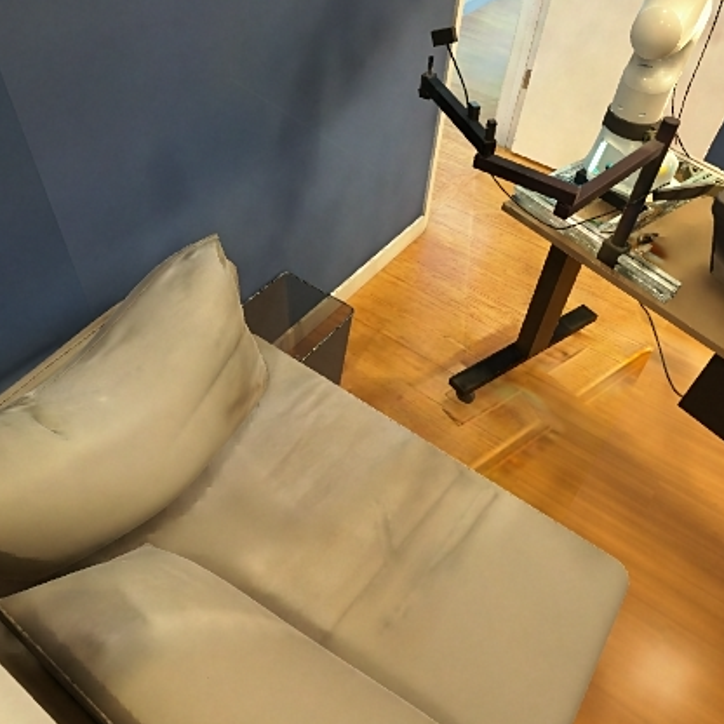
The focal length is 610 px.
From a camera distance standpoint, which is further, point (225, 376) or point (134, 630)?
point (225, 376)

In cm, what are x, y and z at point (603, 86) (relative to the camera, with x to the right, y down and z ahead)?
(101.2, -116.1, 250.6)

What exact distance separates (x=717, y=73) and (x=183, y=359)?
7.489 ft

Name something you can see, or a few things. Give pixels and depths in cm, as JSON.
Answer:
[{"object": "sofa pillow", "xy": [164, 413], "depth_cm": 105.8}]

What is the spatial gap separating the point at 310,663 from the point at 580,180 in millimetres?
1180

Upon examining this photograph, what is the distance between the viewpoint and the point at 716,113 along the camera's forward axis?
2315mm

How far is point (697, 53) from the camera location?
2.233 m

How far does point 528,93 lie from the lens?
2.720m

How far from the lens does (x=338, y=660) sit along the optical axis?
0.893 metres

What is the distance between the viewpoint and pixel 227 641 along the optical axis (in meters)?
0.791

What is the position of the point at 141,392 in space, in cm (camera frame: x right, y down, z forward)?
(-38.0, 5.1, 105.6)

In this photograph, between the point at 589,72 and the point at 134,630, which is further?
the point at 589,72

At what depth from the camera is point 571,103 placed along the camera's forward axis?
2.628 meters

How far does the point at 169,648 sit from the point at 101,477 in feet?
1.005

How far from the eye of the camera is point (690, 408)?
1.335 metres

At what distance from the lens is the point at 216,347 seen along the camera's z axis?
3.673 feet

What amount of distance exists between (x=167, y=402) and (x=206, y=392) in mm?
75
